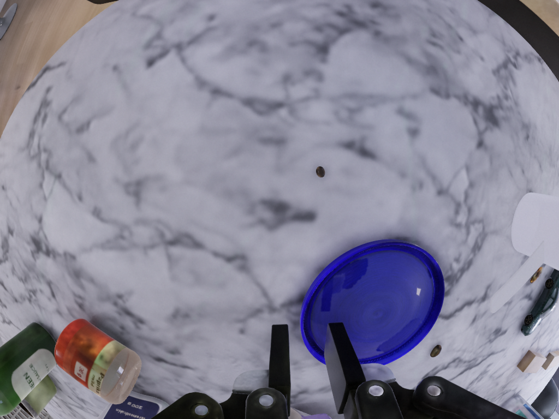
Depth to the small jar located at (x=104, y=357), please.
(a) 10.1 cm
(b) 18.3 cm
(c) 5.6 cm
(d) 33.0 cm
(a)

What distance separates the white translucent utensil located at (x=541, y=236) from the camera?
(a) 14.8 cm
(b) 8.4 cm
(b)

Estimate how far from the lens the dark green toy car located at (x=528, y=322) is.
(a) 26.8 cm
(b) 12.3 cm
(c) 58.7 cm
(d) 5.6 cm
(b)

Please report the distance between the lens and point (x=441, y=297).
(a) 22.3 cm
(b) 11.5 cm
(b)

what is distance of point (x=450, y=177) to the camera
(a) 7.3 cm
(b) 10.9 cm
(b)

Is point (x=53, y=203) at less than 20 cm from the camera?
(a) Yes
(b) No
(a)

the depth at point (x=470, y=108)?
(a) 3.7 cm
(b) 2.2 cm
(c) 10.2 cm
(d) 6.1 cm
(c)

